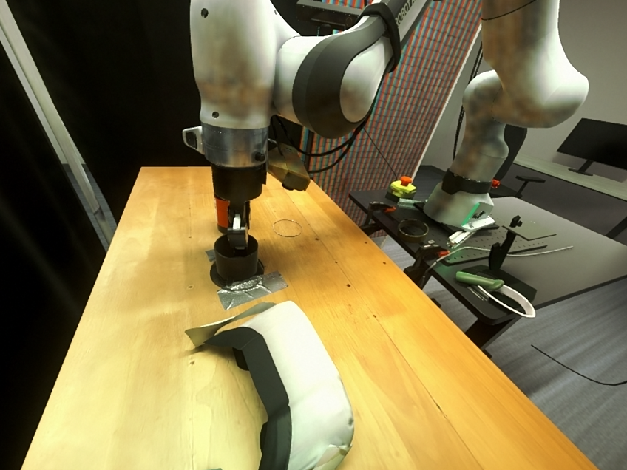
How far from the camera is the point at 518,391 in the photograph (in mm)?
358

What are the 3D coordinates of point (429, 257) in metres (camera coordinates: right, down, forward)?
(0.304, 0.061, 0.631)

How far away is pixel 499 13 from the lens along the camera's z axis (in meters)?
0.45

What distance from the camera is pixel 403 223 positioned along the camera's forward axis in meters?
0.71

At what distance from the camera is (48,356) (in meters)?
0.58

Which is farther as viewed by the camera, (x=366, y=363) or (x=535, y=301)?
(x=535, y=301)

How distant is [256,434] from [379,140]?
1.49 m

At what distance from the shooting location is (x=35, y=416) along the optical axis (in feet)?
1.48

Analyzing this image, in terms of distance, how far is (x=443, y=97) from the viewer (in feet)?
4.66

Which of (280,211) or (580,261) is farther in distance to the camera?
(580,261)

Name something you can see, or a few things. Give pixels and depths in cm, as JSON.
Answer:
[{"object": "tape roll", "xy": [412, 239], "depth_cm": 65.7}, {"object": "emergency stop button", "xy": [395, 191], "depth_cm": 87.3}, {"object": "black cup holder", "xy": [240, 278], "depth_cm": 41.1}]

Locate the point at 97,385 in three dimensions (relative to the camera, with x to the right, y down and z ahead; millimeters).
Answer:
(-266, 183, 257)

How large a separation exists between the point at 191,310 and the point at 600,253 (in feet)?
4.08

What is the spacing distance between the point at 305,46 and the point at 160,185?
0.64 meters

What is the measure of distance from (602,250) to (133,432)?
52.97 inches

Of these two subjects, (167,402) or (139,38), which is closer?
(167,402)

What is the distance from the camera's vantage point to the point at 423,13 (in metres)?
0.28

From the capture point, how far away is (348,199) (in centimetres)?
160.1
